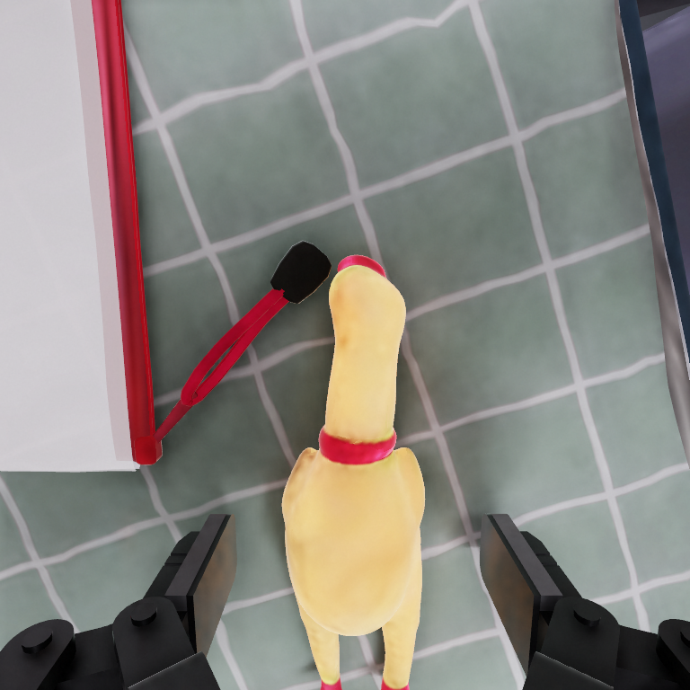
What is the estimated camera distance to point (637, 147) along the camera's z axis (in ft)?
0.411

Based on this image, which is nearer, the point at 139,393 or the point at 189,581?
the point at 189,581

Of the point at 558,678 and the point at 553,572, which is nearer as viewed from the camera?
the point at 558,678

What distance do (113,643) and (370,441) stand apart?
0.072 m

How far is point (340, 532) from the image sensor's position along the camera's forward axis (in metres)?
0.116

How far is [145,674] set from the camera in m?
0.079

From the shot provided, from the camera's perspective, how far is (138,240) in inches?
4.99

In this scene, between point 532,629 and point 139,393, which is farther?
point 139,393

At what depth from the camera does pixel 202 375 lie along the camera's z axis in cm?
13.0

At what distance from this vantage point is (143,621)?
8.9 centimetres

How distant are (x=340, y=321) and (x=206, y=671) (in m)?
0.080

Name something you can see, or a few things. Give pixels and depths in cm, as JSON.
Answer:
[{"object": "yellow rubber chicken", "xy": [342, 579], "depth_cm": 11.8}]

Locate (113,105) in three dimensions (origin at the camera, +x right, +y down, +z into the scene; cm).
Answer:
(-6.2, -6.5, 11.8)

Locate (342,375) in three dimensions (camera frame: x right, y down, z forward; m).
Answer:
(-0.001, 0.009, 0.121)

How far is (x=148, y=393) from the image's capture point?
13.4cm

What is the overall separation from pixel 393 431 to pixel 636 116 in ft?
0.369

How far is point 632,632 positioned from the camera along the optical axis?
3.70 inches

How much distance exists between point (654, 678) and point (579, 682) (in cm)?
2.5
